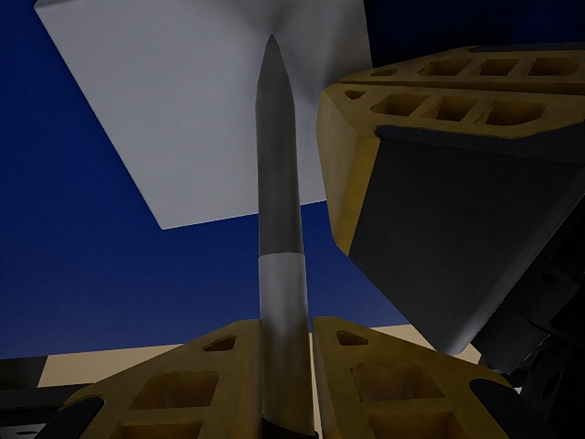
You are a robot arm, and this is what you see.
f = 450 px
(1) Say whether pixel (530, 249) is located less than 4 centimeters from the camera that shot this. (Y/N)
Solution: N
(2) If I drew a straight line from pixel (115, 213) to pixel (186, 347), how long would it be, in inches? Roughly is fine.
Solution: My estimate is 4 inches.
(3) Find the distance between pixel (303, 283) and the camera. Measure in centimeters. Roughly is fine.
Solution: Its depth is about 10 centimeters.
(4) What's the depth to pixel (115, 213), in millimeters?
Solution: It's roughly 163 millimeters from the lens.
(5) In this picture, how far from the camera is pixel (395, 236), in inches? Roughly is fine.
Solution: Pixel (395, 236) sits about 4 inches away.
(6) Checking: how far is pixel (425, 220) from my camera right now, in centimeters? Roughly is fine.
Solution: The camera is 9 centimeters from pixel (425, 220).
